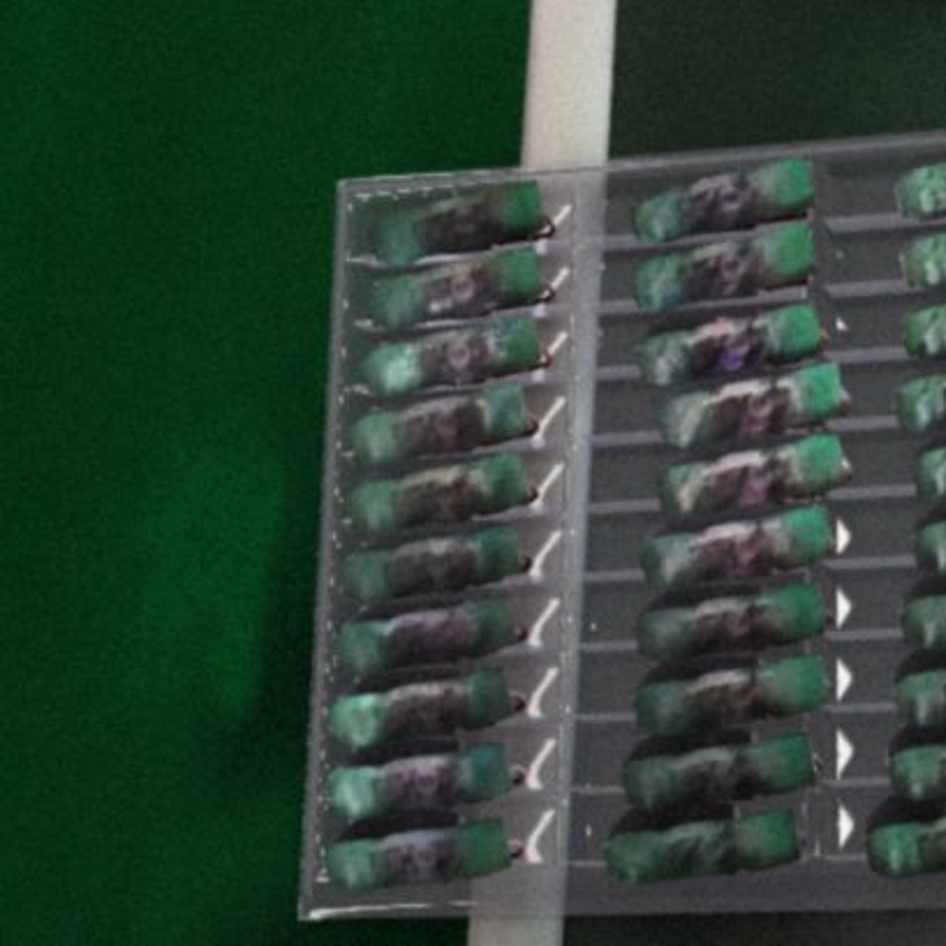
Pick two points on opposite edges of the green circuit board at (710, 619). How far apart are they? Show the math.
Real size ≈ 7.6 cm
Edges: (634, 630), (823, 604)
Size in pixels = √((823 - 634)² + (630 - 604)²) = 191 px
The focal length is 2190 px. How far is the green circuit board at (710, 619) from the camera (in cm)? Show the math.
Depth = focal length · real size / size in pixels = 2190 · 7.6 / 191 = 87.1 cm
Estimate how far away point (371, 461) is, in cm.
89.7
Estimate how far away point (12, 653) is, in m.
0.963
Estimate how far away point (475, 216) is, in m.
0.903
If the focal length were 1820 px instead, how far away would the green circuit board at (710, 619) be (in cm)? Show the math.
Depth = focal length · real size / size in pixels = 1820 · 7.6 / 191 = 72.4 cm
